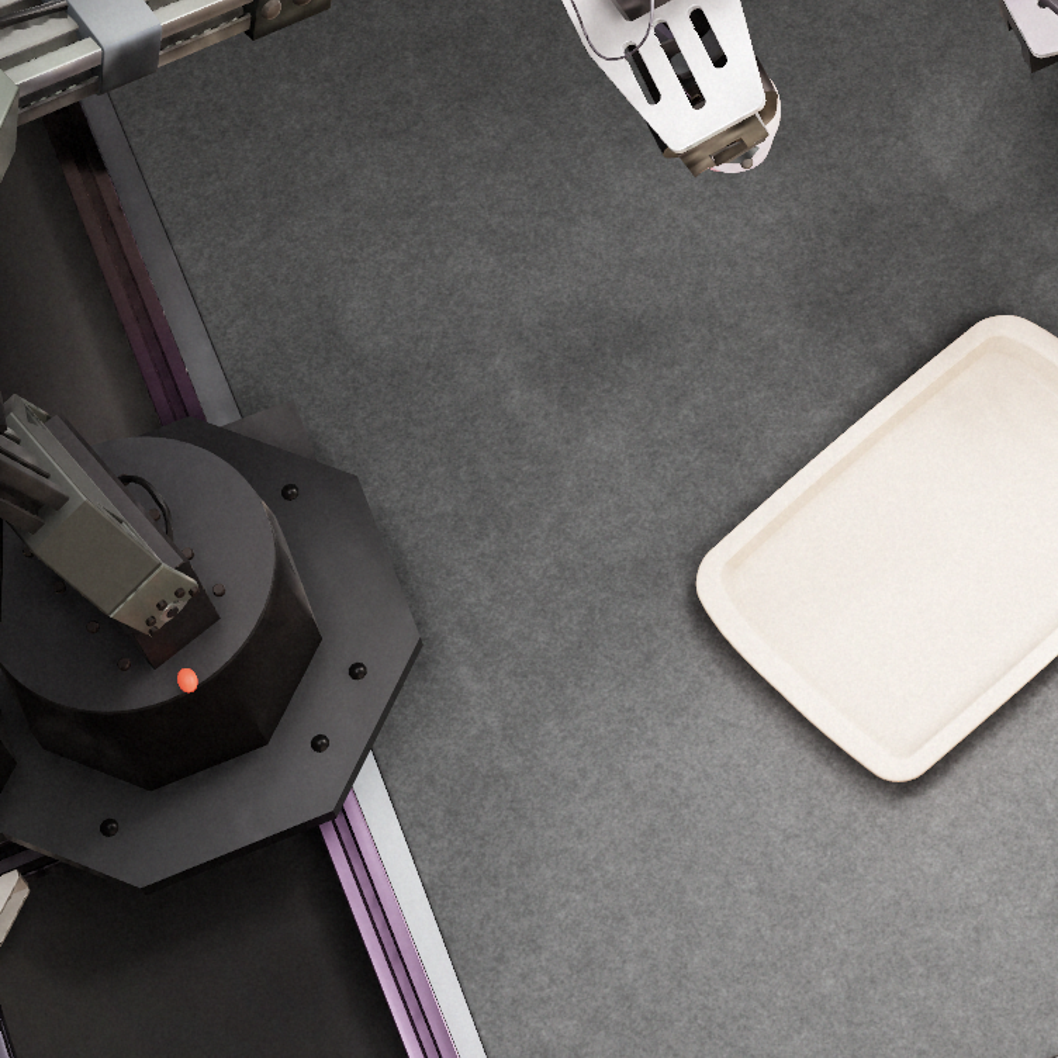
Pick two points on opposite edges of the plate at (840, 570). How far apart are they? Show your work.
Actual size ~ 14.2 cm
Opposite edges: (849, 429), (1055, 657)
Apparent size = sqrt((1055 - 849)**2 + (657 - 429)**2) = 307 px
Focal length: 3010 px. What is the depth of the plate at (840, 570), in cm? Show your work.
Depth = focal length * actual size / apparent size = 3010 * 14.2 / 307 = 139.2 cm
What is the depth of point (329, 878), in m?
1.288
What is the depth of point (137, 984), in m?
1.270
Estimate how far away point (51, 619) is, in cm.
122.4
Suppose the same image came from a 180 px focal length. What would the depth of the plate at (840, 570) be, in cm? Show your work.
Depth = focal length * actual size / apparent size = 180 * 14.2 / 307 = 8.3 cm
